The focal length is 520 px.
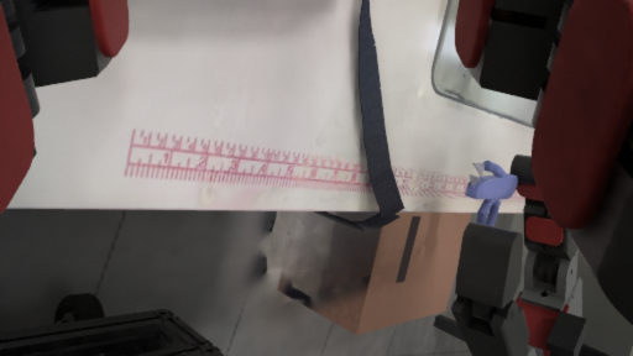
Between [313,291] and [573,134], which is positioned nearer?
[573,134]

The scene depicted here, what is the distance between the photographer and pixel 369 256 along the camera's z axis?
1.349 meters

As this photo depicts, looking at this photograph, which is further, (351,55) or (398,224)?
(398,224)

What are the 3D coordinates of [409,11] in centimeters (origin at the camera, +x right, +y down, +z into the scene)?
(7.8, -13.8, 43.3)

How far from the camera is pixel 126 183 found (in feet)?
0.939

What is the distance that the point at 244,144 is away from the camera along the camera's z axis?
33.9cm

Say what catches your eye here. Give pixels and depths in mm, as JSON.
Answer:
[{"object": "dark strap", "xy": [385, 176], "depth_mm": 441}, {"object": "purple thread snips", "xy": [493, 194], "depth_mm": 410}]

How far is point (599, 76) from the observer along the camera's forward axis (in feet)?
0.233

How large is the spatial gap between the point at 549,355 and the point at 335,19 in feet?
1.224

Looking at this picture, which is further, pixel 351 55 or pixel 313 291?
pixel 313 291

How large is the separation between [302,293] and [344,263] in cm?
17.9

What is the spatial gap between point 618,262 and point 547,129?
1.11 inches

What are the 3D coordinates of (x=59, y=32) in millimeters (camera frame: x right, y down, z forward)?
(-61, -34, 123)

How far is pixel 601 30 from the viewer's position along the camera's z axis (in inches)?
2.82

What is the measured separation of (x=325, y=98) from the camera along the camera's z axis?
385 millimetres

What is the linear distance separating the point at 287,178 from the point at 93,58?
25.0 cm

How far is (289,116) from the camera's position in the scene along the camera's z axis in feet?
1.191

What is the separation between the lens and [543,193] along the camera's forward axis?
88mm
